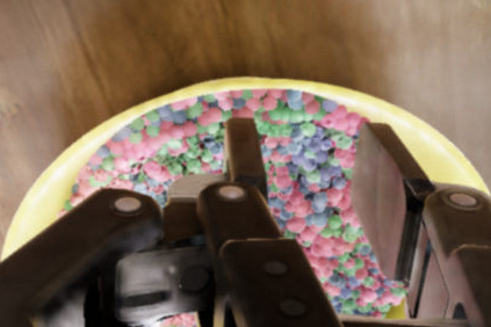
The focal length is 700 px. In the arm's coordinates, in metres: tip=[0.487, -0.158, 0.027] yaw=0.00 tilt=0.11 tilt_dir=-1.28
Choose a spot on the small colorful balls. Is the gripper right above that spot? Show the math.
Small colorful balls: at (178, 132)
Where the gripper would land: (281, 88)
Error right in the picture ≈ -0.028 m
Error up in the picture ≈ -0.031 m
Picture right, in the arm's axes = (cos(yaw), sin(yaw)) = (cos(0.00), sin(0.00)) = (1.000, 0.000)
Picture up, in the arm's axes = (-sin(yaw), cos(yaw)) = (0.000, 1.000)
Move = error right × picture right + error up × picture up = -0.028 × (1.000, 0.000) + (-0.031) × (0.000, 1.000) = (-0.028, -0.031) m
New position = tip + move = (0.487, -0.158) + (-0.028, -0.031) = (0.459, -0.189) m
Distance to move = √((-0.028)² + (-0.031)²) = 0.042 m
Lined up (within 0.02 m)? 0.042 ≥ 0.02, so no
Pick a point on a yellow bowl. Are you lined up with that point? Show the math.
Yellow bowl: at (412, 132)
Where the gripper would land: (281, 88)
Error right in the picture ≈ 0.045 m
Error up in the picture ≈ -0.018 m
Picture right, in the arm's axes = (cos(yaw), sin(yaw)) = (cos(0.00), sin(0.00)) = (1.000, 0.000)
Picture up, in the arm's axes = (-sin(yaw), cos(yaw)) = (0.000, 1.000)
Move = error right × picture right + error up × picture up = 0.045 × (1.000, 0.000) + (-0.018) × (0.000, 1.000) = (0.045, -0.018) m
New position = tip + move = (0.487, -0.158) + (0.045, -0.018) = (0.532, -0.176) m
Distance to move = √(0.045² + (-0.018)²) = 0.048 m
Lined up (within 0.02 m)? 0.048 ≥ 0.02, so no
